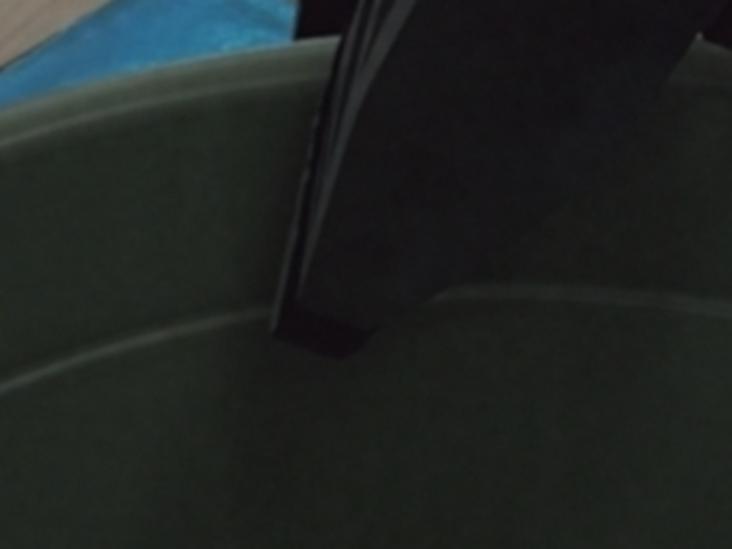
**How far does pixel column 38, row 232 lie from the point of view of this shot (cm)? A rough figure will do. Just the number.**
32

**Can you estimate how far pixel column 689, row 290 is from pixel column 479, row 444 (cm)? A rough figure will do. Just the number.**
3

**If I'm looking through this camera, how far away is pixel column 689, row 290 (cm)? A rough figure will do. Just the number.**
33

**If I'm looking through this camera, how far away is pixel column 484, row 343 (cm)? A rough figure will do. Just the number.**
34

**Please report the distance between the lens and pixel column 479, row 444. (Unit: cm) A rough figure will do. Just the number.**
35

